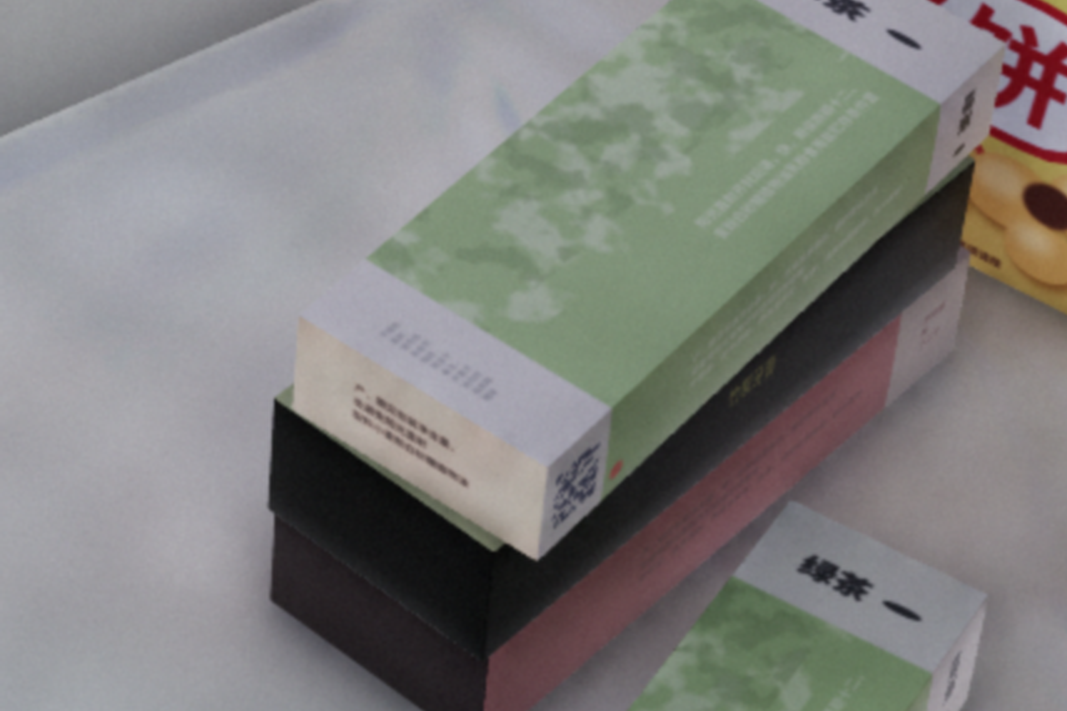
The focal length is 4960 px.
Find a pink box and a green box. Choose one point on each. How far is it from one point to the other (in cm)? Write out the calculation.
Pink box: at (420, 677), depth ≈ 116.9 cm
Green box: at (537, 250), depth ≈ 114.2 cm
Offset across the image ≈ 10.5 cm
Depth offset = 116.9 - 114.2 = 2.7 cm
Straight-line distance = √(offset across the image² + depth offset²) = √(10.5² + 2.7²) = 10.8 cm
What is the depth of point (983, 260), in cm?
130.5
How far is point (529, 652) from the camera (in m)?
1.16
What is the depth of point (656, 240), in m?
1.15
